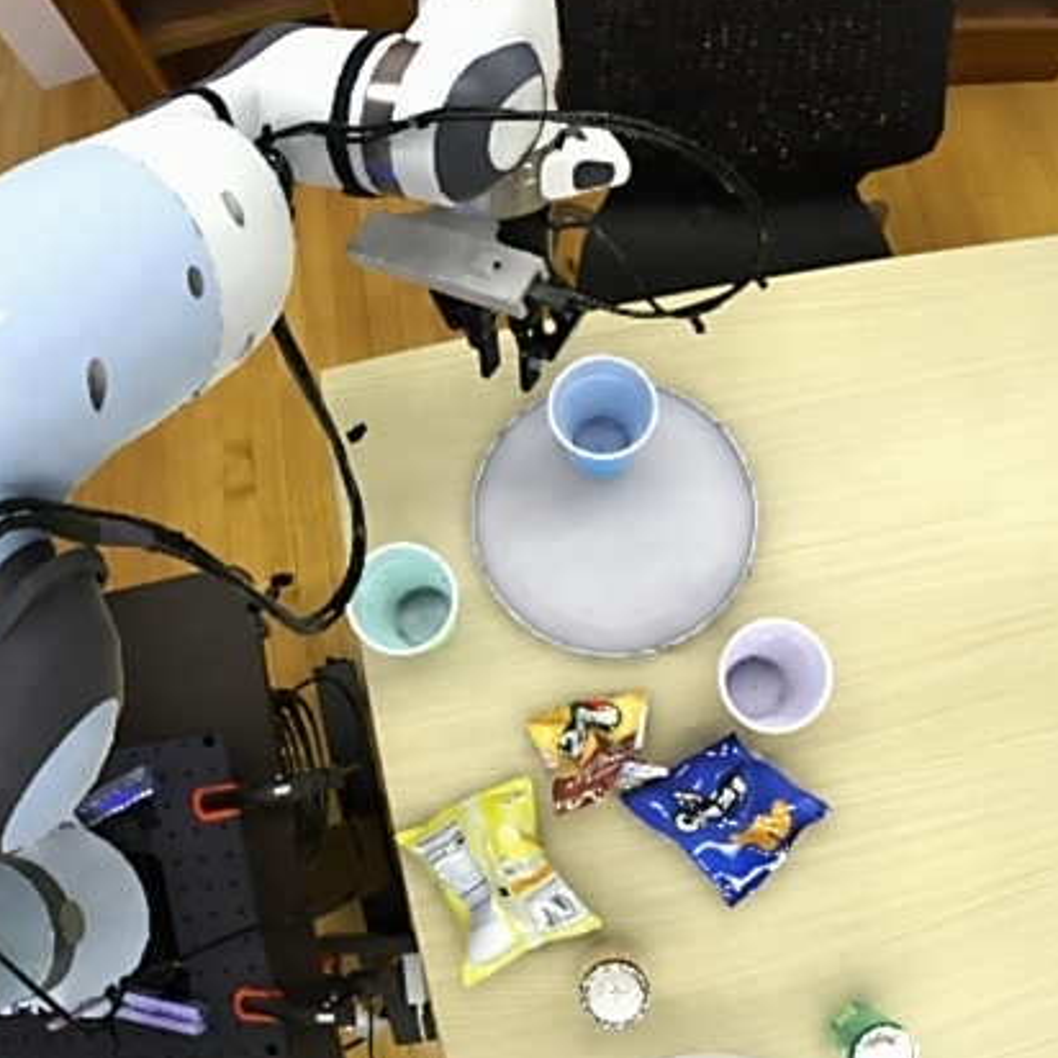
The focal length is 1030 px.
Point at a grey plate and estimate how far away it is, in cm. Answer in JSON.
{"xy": [537, 507], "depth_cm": 95.7}
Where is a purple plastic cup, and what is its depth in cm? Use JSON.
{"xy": [787, 697], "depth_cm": 90.7}
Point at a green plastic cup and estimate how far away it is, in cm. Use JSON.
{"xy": [401, 599], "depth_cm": 93.8}
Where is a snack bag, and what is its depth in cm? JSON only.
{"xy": [566, 738], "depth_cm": 88.7}
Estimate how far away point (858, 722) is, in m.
0.913
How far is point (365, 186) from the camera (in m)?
0.545
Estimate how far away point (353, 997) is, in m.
0.824
